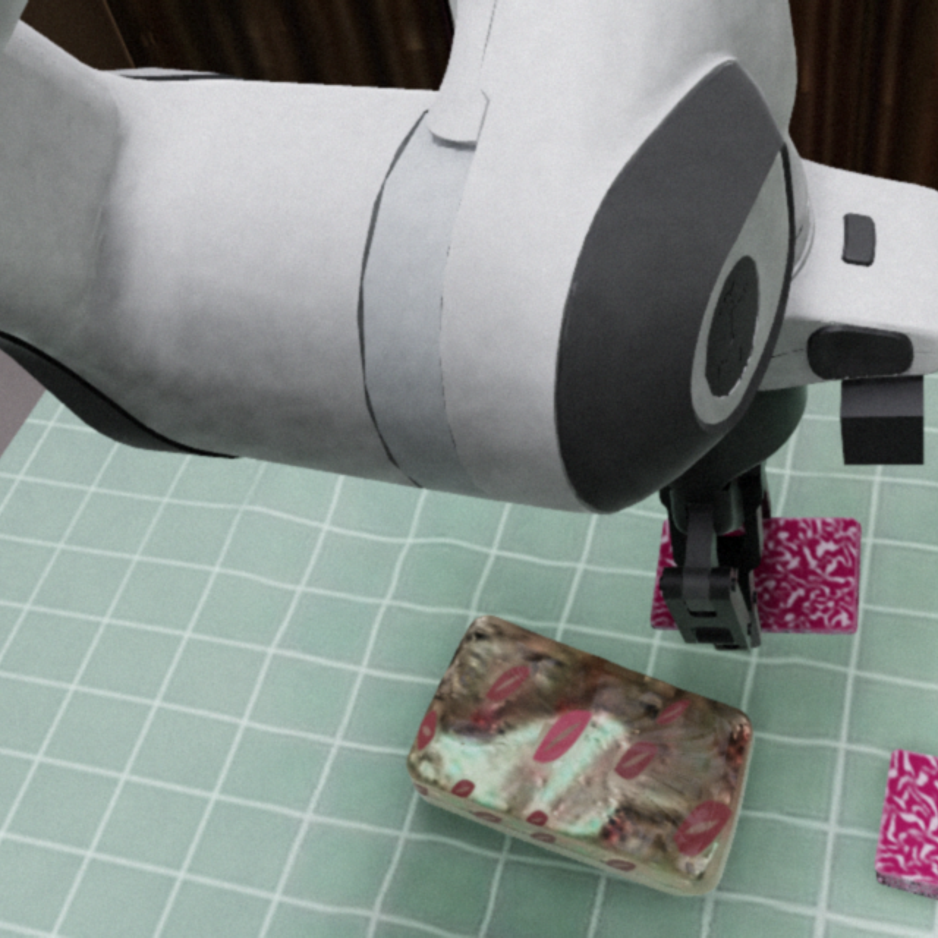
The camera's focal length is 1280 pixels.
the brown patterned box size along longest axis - 5.8 inches
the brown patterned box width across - 3.4 inches
